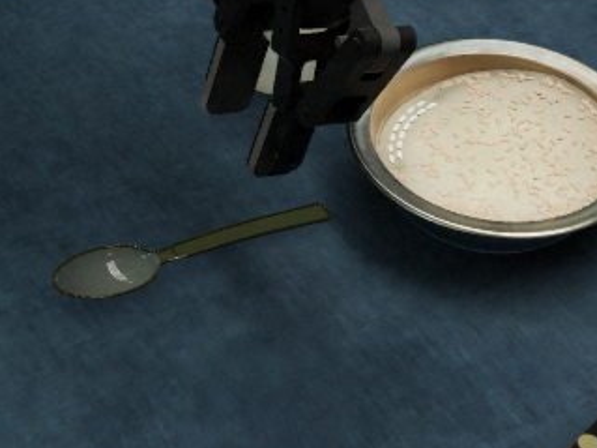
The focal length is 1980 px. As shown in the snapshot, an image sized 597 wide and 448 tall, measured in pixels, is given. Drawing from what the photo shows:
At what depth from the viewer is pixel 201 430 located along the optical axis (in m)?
0.818

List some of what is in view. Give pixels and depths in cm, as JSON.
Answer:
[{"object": "metal bowl", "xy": [427, 64], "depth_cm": 94.4}, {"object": "spoon", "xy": [131, 270], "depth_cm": 88.1}]

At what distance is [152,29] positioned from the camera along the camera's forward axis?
1.009 metres

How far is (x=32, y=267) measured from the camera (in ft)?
2.887

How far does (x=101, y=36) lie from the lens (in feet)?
3.286

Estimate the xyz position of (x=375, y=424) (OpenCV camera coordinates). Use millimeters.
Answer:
(32, 83, 827)

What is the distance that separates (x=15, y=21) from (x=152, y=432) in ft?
0.923

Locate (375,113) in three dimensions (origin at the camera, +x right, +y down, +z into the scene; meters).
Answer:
(0.035, -0.051, 0.918)

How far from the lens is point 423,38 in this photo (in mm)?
1017

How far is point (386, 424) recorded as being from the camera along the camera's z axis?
82.7 cm

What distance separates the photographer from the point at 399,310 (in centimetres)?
87.6

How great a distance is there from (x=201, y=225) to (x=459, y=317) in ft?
0.412

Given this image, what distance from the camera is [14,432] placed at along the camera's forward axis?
2.657 feet
